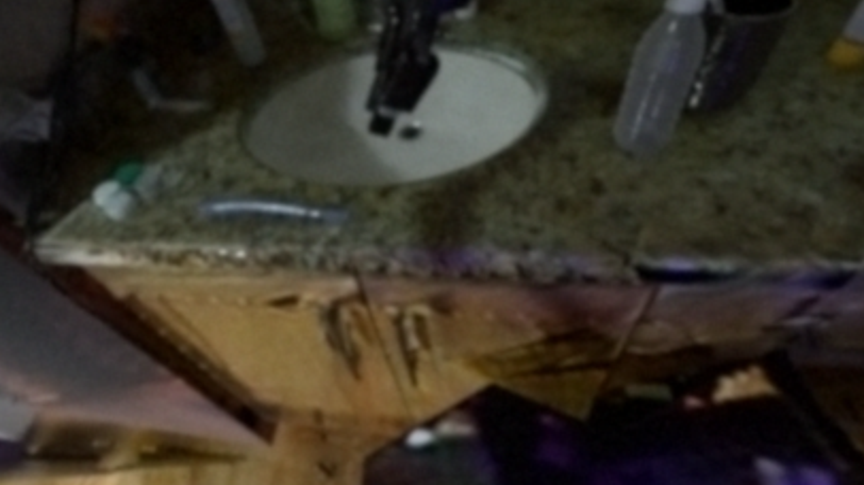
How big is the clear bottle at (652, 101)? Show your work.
True size ≈ 13.6 cm
Opposite edges: (635, 153), (682, 12)
Size in pixels = sqrt((682 - 635)^2 + (153 - 12)^2) = 149 px
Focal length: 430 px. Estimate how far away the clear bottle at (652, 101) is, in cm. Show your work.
Depth = focal length * true size / size in pixels = 430 * 13.6 / 149 = 39.2 cm
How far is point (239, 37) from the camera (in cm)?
68.2
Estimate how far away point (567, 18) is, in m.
0.668
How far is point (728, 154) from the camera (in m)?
0.435
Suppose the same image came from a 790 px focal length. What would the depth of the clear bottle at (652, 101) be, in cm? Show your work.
Depth = focal length * true size / size in pixels = 790 * 13.6 / 149 = 72.1 cm
